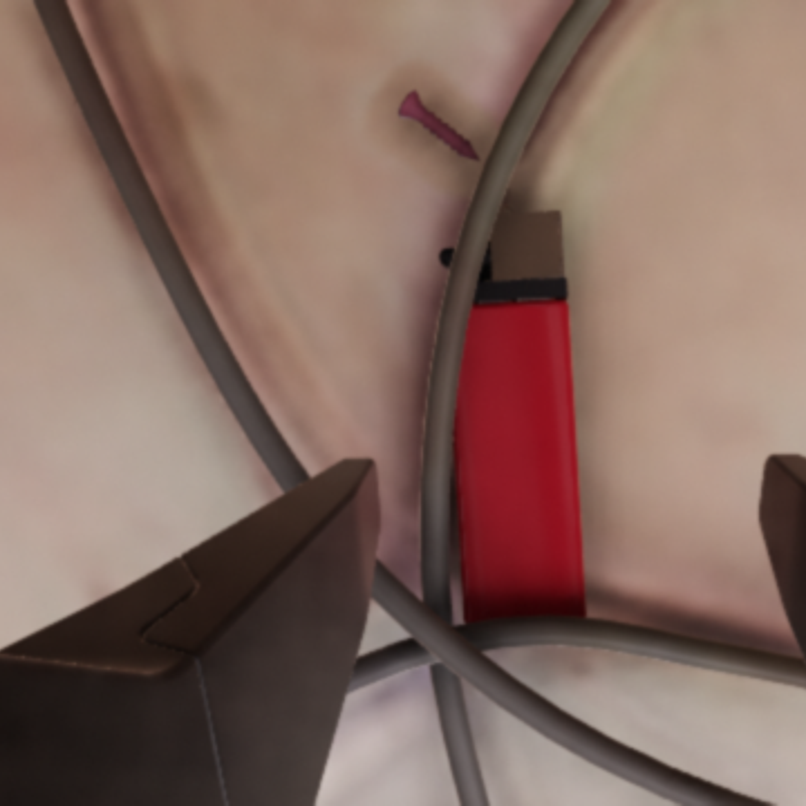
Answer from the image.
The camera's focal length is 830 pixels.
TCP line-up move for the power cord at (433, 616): left: 0.022 m, down: 0.035 m
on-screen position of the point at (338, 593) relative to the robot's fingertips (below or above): below
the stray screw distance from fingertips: 0.085 m
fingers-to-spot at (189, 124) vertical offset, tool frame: up: 0.041 m
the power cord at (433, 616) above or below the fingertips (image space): below
